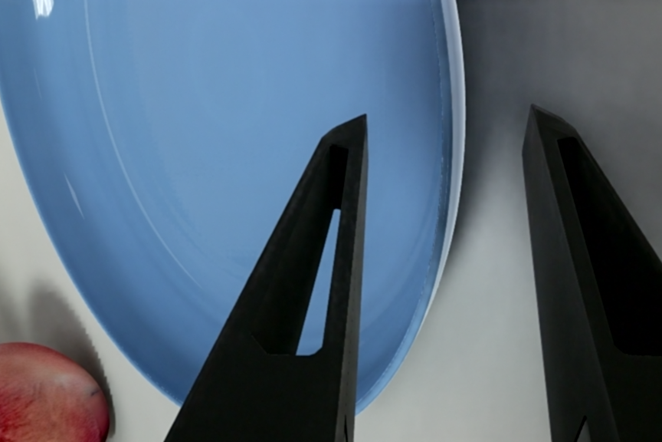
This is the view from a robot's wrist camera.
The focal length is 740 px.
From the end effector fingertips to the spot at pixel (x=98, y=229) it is 7in.
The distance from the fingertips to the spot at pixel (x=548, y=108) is 1in.
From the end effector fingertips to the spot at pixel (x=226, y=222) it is 5in.
